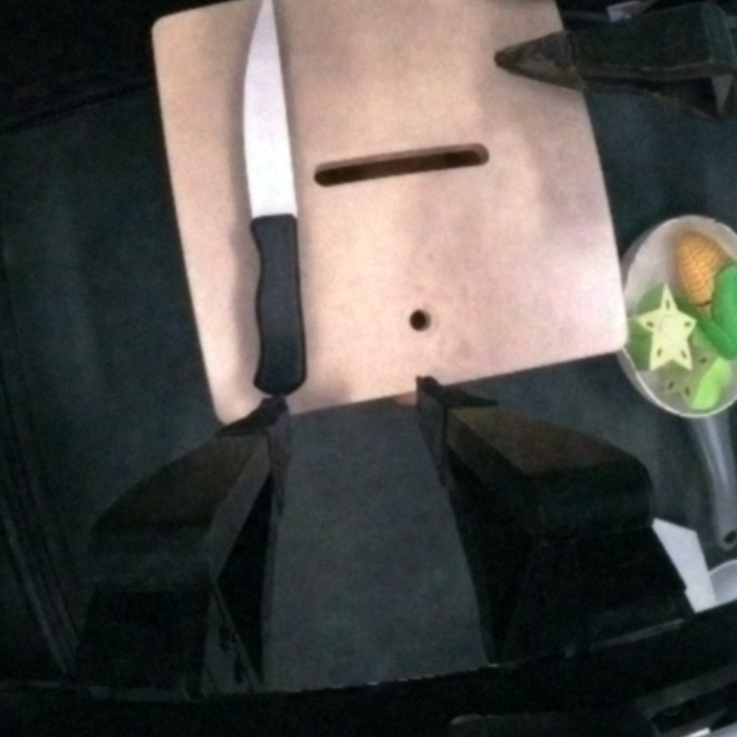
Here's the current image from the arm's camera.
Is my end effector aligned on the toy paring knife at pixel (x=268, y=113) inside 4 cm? Nope.
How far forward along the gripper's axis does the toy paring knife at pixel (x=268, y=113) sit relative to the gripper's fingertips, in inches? 2.2
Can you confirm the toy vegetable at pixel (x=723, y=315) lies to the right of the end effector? Yep.
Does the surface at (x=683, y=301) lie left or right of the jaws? right
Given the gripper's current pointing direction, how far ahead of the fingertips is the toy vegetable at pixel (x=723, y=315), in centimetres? 9.5
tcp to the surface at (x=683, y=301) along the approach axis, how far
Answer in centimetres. 11.5
